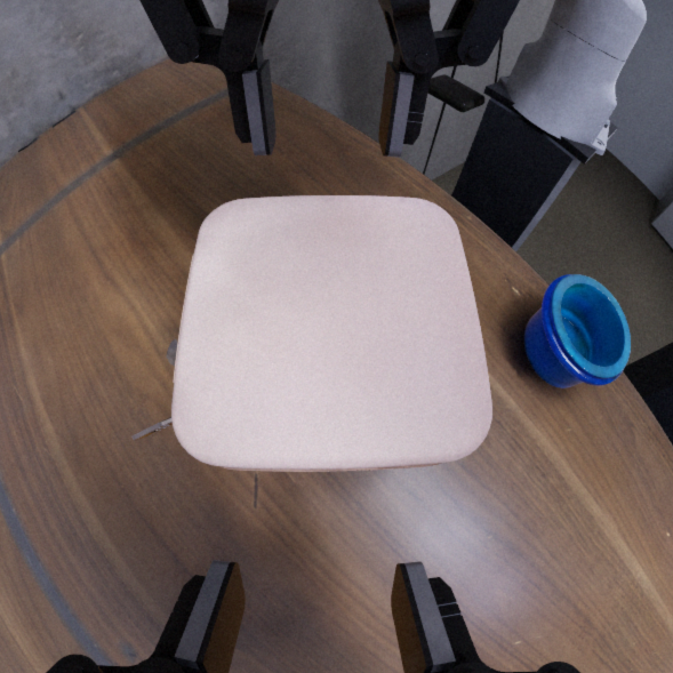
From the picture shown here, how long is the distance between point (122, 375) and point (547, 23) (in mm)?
590

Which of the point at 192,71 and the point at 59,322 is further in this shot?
the point at 192,71

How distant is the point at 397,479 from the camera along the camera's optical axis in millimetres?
206

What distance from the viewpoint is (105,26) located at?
298 mm

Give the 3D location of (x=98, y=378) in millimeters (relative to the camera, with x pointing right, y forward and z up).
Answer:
(-177, 222, -30)

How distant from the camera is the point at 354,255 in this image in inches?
4.53

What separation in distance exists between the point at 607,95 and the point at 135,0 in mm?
661

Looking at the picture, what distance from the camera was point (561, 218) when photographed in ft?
4.793

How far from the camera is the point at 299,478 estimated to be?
20.5 cm

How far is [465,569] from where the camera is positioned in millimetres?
184

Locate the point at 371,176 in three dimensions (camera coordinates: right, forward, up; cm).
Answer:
(3.3, 30.0, 14.6)

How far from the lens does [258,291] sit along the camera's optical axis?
0.356ft

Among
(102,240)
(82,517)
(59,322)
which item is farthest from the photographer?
(102,240)

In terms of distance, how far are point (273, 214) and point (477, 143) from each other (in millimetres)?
479

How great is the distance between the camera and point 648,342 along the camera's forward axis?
123.1 cm

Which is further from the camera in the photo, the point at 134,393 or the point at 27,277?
the point at 27,277

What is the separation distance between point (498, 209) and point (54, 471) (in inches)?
25.60
